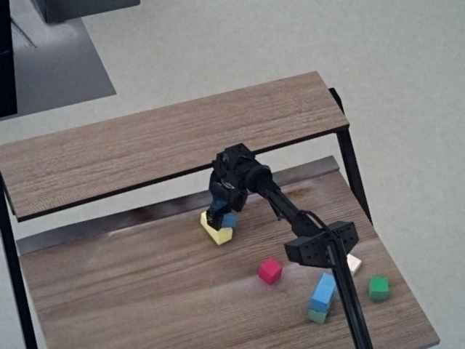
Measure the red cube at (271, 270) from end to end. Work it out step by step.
Real span ≈ 4.1 cm
Opposite edges: (262, 279), (278, 264)
Span in pixels = sqrt((278 - 262)^2 + (279 - 264)^2) = 22 px
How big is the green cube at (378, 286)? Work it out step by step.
Real span ≈ 4.0 cm
Opposite edges: (377, 300), (379, 277)
Span in pixels = sqrt((379 - 377)^2 + (300 - 277)^2) = 23 px
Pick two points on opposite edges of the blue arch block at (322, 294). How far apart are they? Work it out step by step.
Real span ≈ 6.7 cm
Opposite edges: (316, 310), (331, 275)
Span in pixels = sqrt((331 - 316)^2 + (310 - 275)^2) = 38 px
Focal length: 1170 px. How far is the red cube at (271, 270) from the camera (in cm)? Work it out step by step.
Depth = focal length * real span / span in pixels = 1170 * 4.1 / 22 = 218.0 cm
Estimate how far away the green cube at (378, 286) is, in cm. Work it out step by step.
Depth = focal length * real span / span in pixels = 1170 * 4.0 / 23 = 203.5 cm
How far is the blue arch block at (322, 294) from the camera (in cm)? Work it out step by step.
Depth = focal length * real span / span in pixels = 1170 * 6.7 / 38 = 206.3 cm
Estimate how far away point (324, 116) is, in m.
2.169
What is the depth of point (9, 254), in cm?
205.5
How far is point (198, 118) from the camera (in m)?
2.139
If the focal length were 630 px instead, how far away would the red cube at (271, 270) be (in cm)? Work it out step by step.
Depth = focal length * real span / span in pixels = 630 * 4.1 / 22 = 117.4 cm
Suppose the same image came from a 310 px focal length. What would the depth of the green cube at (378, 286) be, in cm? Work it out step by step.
Depth = focal length * real span / span in pixels = 310 * 4.0 / 23 = 53.9 cm
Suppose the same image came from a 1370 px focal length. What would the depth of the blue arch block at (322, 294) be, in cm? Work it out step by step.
Depth = focal length * real span / span in pixels = 1370 * 6.7 / 38 = 241.6 cm
